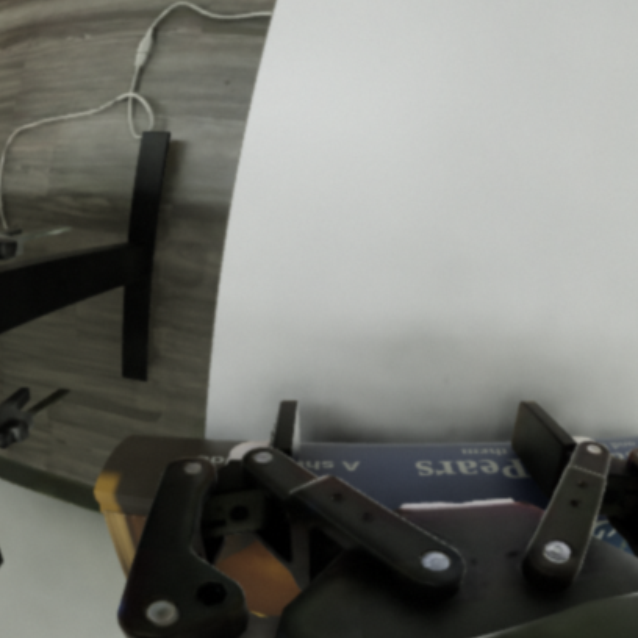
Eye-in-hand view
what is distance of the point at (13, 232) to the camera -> About 422mm
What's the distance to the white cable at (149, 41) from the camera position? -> About 881mm
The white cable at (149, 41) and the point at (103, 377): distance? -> About 920mm
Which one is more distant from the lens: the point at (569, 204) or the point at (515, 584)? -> The point at (569, 204)
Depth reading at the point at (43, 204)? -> About 1004mm
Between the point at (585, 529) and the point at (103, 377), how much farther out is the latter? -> About 1040mm
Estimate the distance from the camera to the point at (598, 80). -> About 130mm
